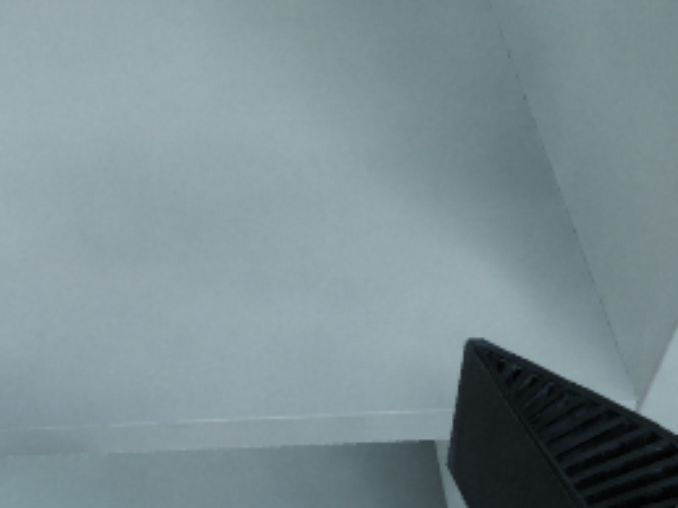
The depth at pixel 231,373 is 234 mm.
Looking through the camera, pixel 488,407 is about 160 mm away.
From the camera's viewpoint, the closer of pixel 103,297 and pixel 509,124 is pixel 103,297.
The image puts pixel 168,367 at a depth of 234 mm.
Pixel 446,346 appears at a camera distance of 241 mm.
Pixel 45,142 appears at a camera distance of 293 mm.
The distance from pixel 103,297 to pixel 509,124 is 135 mm.
